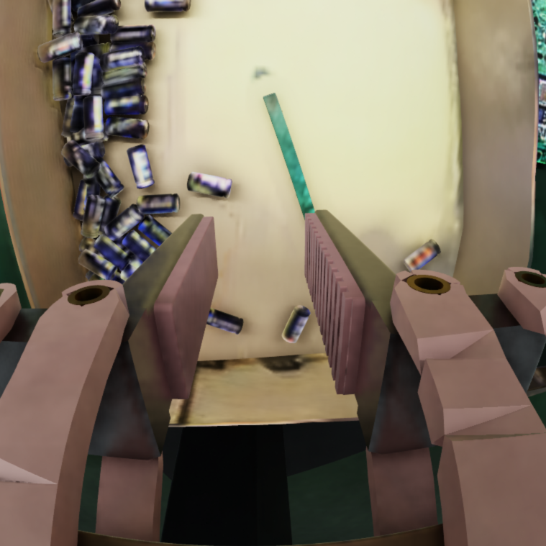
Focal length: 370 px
(1) Tell me if the tool tip is pointed at the capacitor at 208,183 with no more than 40 mm of miss. Write 1 for yes and 0 for no.
Solution: 1
(2) pixel 482,277 or the thin green strip at 286,152 closer to fingers
Solution: The thin green strip at 286,152
(3) Given the wrist camera frame, should the end effector be moved up or down to point directly at pixel 475,103?
Solution: Up
(4) From the wrist cam's point of view, where is pixel 256,500 relative to the gripper's aim, horizontally and vertically?
Solution: Left: 9 mm; down: 382 mm
